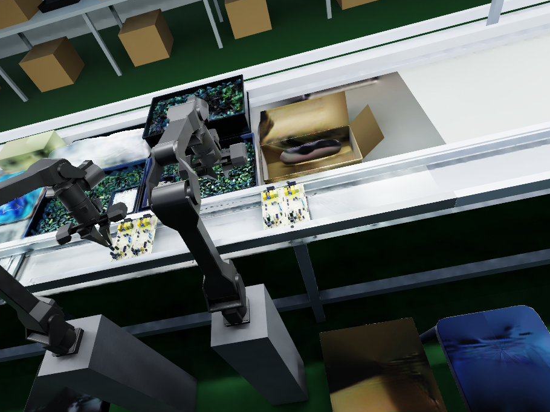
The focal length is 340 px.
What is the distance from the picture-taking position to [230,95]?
50.82 inches

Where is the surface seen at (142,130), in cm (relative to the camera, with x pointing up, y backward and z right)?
(29.1, -131.7, -51.1)

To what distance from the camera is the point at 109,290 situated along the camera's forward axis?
1.847 metres

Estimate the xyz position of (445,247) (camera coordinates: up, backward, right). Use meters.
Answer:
(-0.195, -1.590, 0.788)

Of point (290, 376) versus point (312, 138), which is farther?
point (312, 138)

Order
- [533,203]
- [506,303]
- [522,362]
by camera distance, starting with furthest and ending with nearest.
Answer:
[533,203] > [506,303] > [522,362]

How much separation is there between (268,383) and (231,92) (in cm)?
102.3

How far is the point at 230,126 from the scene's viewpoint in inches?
47.53

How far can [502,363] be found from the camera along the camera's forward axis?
986 millimetres

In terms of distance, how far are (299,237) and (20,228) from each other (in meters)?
1.085

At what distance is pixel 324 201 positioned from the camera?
1020mm

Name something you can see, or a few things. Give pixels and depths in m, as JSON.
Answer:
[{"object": "dark capacitor bin", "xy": [248, 137], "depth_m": 1.227}, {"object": "cream circuit board", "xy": [139, 231], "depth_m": 1.025}, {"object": "metal rail", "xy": [236, 197], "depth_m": 1.031}]

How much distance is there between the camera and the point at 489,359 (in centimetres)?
100.0

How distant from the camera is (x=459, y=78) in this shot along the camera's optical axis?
129.1 centimetres

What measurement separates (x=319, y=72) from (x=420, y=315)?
1.077 meters

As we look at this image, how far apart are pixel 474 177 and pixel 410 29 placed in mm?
831

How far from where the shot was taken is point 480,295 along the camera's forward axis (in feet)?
4.661

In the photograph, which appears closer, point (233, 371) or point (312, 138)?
point (312, 138)
